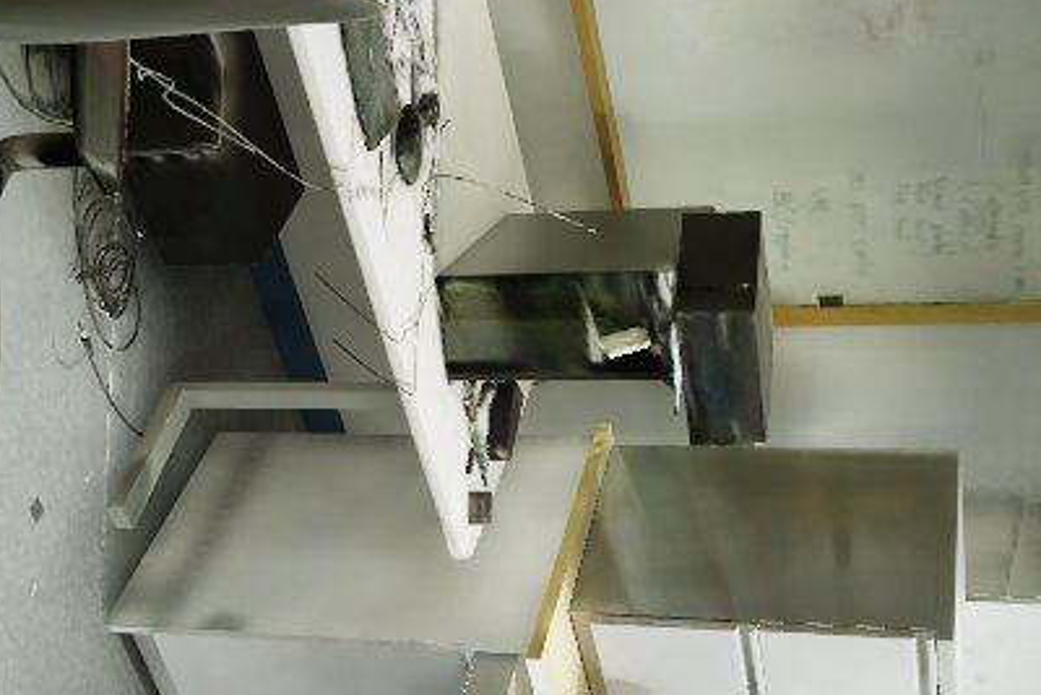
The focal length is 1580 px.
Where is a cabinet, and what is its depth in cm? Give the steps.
Location: (821, 659)
Edges: (569, 607), (964, 612)
Size in the image = √((964 − 569)² + (612 − 607)²) = 395 px
True size ≈ 69.8 cm
Depth = focal length × true size / size in the image = 1580 × 69.8 / 395 = 279.2 cm
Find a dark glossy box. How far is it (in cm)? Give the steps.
Location: (532, 308)
Edges: (439, 272), (673, 308)
Size in the image = √((673 − 439)² + (308 − 272)²) = 237 px
True size ≈ 41.9 cm
Depth = focal length × true size / size in the image = 1580 × 41.9 / 237 = 279.3 cm
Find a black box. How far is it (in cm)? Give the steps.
Location: (735, 324)
Edges: (723, 210), (723, 444)
Size in the image = 444 − 210 = 234 px
True size ≈ 40.6 cm
Depth = focal length × true size / size in the image = 1580 × 40.6 / 234 = 274.1 cm
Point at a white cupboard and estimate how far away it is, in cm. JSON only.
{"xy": [1021, 662], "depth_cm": 341.6}
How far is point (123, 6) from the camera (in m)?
1.613
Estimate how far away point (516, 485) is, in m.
3.174
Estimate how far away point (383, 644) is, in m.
2.887
